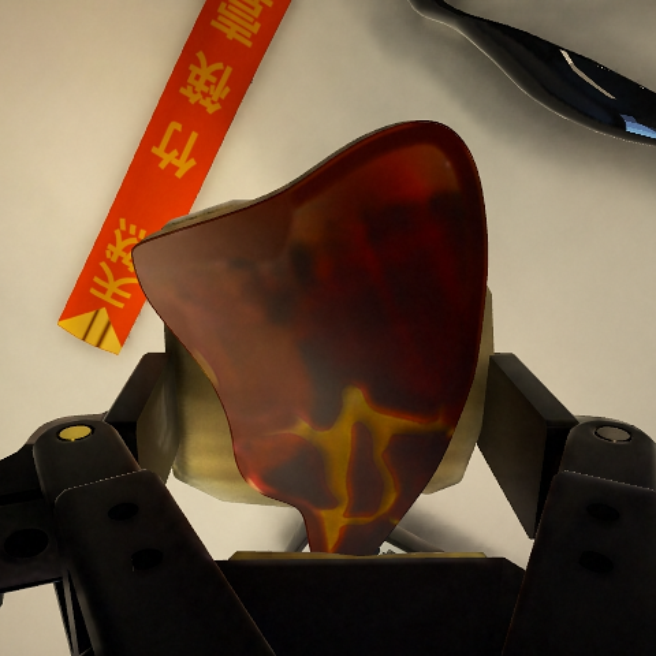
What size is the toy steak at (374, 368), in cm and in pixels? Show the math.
True size ≈ 6.6 cm
Endpoints: (288, 183), (427, 482)
Size in pixels = √((427 - 288)² + (482 - 183)²) = 330 px
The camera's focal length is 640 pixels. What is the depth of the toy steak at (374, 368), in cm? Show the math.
Distance = focal length · true size / size in pixels = 640 · 6.6 / 330 = 12.8 cm
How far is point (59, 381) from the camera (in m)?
0.263
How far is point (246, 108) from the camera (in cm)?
23.3
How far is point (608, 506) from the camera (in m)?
0.069
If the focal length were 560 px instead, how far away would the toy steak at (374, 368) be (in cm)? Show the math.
Distance = focal length · true size / size in pixels = 560 · 6.6 / 330 = 11.2 cm
